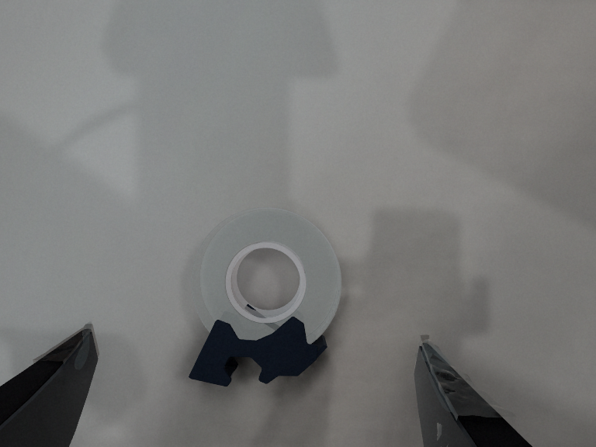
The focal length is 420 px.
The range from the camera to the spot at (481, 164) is 15.1cm.
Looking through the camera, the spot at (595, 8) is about 15.0cm away.
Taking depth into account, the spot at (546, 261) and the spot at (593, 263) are 1.6cm apart.
